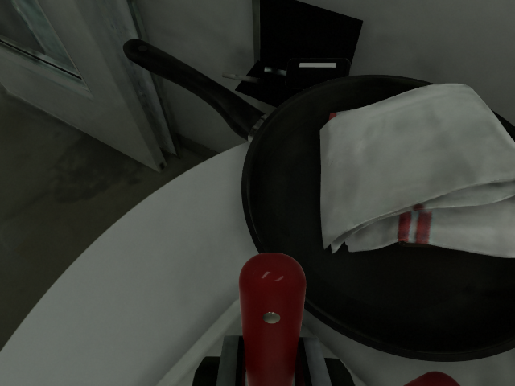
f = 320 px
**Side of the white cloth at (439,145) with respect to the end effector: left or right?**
Measured against the claw, the white cloth at (439,145) lies right.

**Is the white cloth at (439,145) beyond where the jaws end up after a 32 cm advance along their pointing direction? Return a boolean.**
False

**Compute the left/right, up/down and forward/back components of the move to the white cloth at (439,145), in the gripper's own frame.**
The hand-frame displacement from the fingertips to the white cloth at (439,145) is 16.1 cm to the right, 3.8 cm up and 21.0 cm forward.

